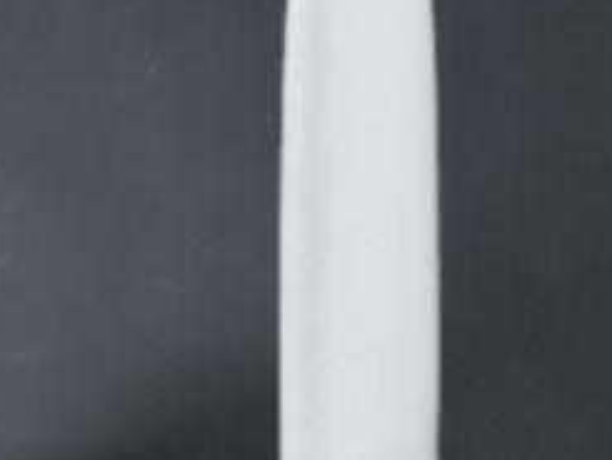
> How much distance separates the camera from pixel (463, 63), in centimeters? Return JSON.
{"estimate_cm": 32.9}
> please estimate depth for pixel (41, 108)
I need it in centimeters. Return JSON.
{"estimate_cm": 33.6}
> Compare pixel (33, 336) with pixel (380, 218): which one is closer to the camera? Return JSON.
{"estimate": "pixel (380, 218)"}
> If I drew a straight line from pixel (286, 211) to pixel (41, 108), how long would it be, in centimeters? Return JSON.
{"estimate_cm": 18.7}
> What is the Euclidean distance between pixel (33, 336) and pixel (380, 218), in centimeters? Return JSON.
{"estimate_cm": 20.1}
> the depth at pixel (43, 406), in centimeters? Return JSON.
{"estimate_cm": 34.8}
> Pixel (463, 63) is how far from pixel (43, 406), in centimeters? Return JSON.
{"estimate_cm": 9.9}
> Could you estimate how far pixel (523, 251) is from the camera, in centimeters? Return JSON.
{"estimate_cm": 33.6}
